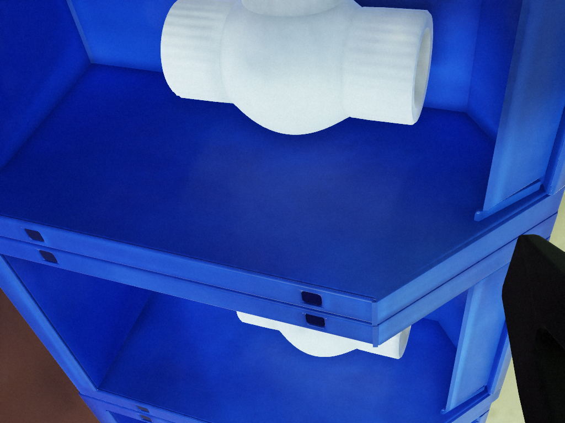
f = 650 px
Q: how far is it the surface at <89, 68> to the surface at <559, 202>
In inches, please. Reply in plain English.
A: Measured in 3D, the distance from the surface at <89, 68> to the surface at <559, 202> is 6.6 in.
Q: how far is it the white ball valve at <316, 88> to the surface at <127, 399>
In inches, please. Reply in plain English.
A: Measured in 3D, the distance from the white ball valve at <316, 88> to the surface at <127, 399> is 7.3 in.
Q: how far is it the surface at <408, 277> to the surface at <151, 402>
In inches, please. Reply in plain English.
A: Measured in 3D, the distance from the surface at <408, 277> to the surface at <151, 402> is 6.4 in.
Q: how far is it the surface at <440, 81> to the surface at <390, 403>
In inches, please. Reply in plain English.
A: Measured in 3D, the distance from the surface at <440, 81> to the surface at <390, 403> is 5.6 in.
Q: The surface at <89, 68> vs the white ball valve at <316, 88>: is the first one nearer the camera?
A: No
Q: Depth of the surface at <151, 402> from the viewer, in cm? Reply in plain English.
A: In camera coordinates, the surface at <151, 402> has a depth of 28.3 cm.
